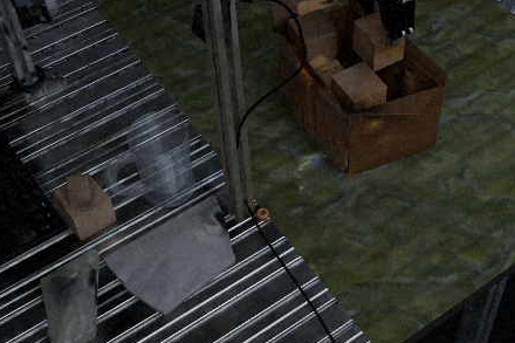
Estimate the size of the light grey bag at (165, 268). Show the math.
True size ≈ 16.3 cm
Endpoints: (127, 290), (228, 232)
Size in pixels = √((228 − 127)² + (290 − 232)²) = 116 px
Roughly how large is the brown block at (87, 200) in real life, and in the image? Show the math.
True size ≈ 7.3 cm
Endpoints: (63, 219), (102, 190)
Size in pixels = √((102 − 63)² + (219 − 190)²) = 49 px
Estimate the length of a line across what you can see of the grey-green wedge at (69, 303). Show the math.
True size ≈ 6.9 cm
Endpoints: (44, 307), (97, 300)
Size in pixels = √((97 − 44)² + (307 − 300)²) = 53 px
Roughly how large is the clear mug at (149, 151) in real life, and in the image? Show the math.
True size ≈ 14.1 cm
Endpoints: (149, 112), (149, 203)
Size in pixels = 203 − 112 = 91 px
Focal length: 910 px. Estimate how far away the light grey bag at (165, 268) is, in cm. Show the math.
Distance from the camera = focal length × true size / size in pixels = 910 × 16.3 / 116 = 127.9 cm
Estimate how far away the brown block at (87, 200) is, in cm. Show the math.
Distance from the camera = focal length × true size / size in pixels = 910 × 7.3 / 49 = 135.6 cm
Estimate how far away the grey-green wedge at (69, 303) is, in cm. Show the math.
Distance from the camera = focal length × true size / size in pixels = 910 × 6.9 / 53 = 118.5 cm
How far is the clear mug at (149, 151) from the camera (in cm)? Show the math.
Distance from the camera = focal length × true size / size in pixels = 910 × 14.1 / 91 = 141.0 cm
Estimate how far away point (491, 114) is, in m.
1.51
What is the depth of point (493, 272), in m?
1.32
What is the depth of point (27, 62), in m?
1.43
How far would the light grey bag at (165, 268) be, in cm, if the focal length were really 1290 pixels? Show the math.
Distance from the camera = focal length × true size / size in pixels = 1290 × 16.3 / 116 = 181.3 cm
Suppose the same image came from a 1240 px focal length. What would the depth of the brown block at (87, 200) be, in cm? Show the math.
Distance from the camera = focal length × true size / size in pixels = 1240 × 7.3 / 49 = 184.7 cm
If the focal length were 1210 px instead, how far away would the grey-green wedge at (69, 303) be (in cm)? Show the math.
Distance from the camera = focal length × true size / size in pixels = 1210 × 6.9 / 53 = 157.5 cm
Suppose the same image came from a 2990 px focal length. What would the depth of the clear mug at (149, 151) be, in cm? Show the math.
Distance from the camera = focal length × true size / size in pixels = 2990 × 14.1 / 91 = 463.3 cm
